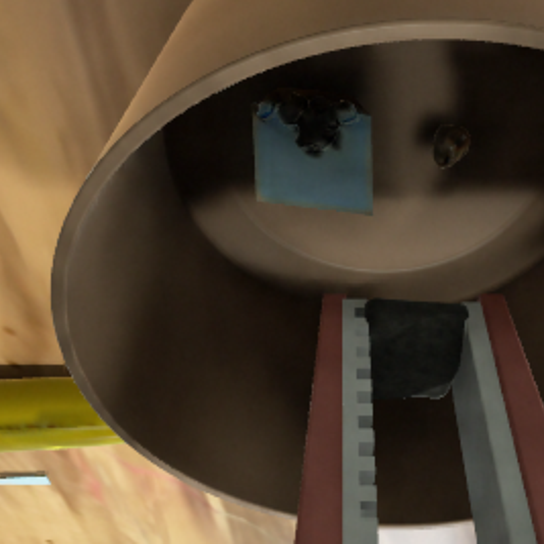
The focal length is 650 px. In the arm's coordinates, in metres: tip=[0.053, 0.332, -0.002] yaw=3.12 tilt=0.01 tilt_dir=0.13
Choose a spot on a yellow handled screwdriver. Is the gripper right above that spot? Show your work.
Yellow handled screwdriver: pixel (47, 406)
Where the gripper would land: (394, 186)
Gap right in the picture ≈ -0.093 m
Gap up in the picture ≈ -0.066 m
Picture right, in the arm's axes = (cos(yaw), sin(yaw)) = (cos(3.12), sin(3.12)) = (-1.000, 0.022)
Picture up, in the arm's axes = (-sin(yaw), cos(yaw)) = (-0.022, -1.000)
Move = gap right × picture right + gap up × picture up = -0.093 × (-1.000, 0.022) + (-0.066) × (-0.022, -1.000) = (0.094, 0.064) m
Goal = tip + move = (0.053, 0.332) + (0.094, 0.064) = (0.147, 0.396) m
Length of the move = √(0.094² + 0.064²) = 0.114 m
Lined up (within 0.02 m)? 0.114 ≥ 0.02, so no
